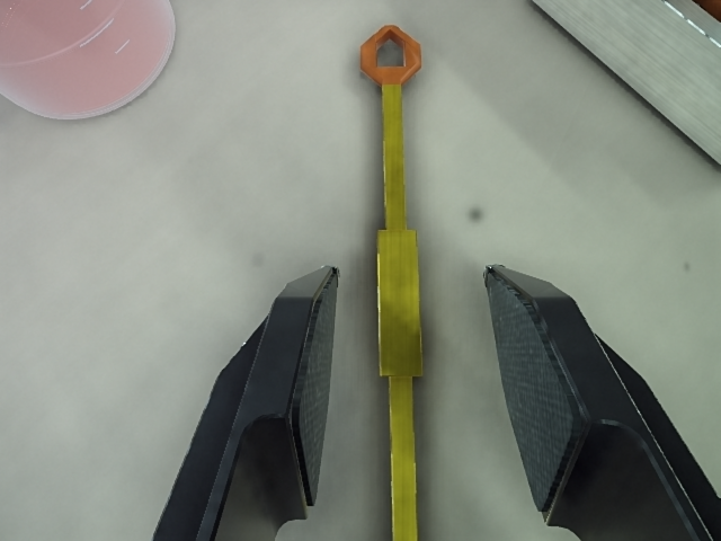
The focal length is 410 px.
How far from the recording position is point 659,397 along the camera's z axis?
11.4cm

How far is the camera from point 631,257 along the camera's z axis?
0.124 m

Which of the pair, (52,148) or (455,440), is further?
(52,148)

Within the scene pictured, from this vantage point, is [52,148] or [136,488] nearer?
[136,488]

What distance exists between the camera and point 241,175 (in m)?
0.134

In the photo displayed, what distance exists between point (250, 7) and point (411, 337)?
0.433ft

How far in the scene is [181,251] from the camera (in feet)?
0.421

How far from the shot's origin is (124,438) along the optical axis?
0.116 m

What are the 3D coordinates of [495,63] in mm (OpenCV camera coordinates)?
(46, -71, 141)

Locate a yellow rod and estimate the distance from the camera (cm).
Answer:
(407,331), 10.9 cm

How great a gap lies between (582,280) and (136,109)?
0.155 m

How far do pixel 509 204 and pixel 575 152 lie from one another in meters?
0.028

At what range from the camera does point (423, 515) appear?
0.358 feet

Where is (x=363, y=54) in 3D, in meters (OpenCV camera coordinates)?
(0.001, -0.070, 0.134)

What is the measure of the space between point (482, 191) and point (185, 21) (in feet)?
0.402

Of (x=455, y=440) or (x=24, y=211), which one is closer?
(x=455, y=440)

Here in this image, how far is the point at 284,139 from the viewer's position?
0.448ft

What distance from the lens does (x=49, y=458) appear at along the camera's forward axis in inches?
4.53
